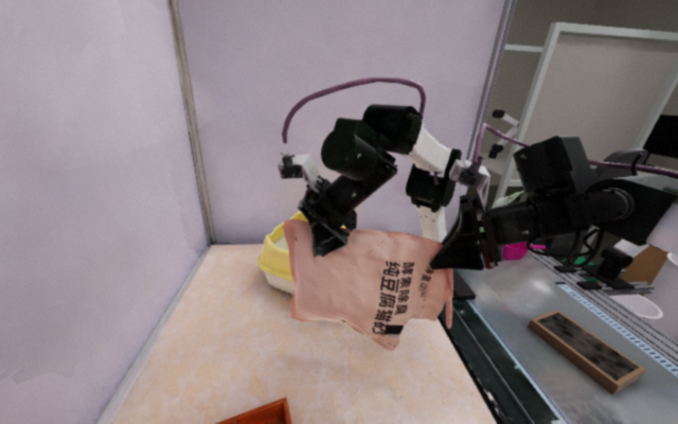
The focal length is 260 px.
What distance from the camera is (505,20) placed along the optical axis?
871mm

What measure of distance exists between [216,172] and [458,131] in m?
0.92

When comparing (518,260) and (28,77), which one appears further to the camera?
(518,260)

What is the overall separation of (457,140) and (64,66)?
3.529 feet

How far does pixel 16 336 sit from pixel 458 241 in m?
0.63

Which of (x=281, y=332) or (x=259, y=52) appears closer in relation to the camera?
(x=281, y=332)

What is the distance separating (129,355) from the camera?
1.882 ft

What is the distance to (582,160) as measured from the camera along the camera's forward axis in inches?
13.18

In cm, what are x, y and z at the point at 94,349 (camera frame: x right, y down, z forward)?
(-44.4, 25.0, 48.0)

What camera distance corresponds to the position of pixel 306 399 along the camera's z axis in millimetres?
522

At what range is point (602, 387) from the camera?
1.884ft

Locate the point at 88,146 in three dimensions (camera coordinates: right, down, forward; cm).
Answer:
(-43.7, -11.4, 45.9)

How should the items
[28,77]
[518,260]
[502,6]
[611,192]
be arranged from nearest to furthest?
[611,192] → [28,77] → [502,6] → [518,260]

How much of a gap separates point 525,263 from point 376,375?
783mm

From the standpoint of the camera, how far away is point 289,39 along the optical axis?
82.1 centimetres

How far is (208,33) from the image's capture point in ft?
2.59

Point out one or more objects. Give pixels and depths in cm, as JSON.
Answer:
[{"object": "flat rectangular block", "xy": [586, 345], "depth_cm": 63.7}]

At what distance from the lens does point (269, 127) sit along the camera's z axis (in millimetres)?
919
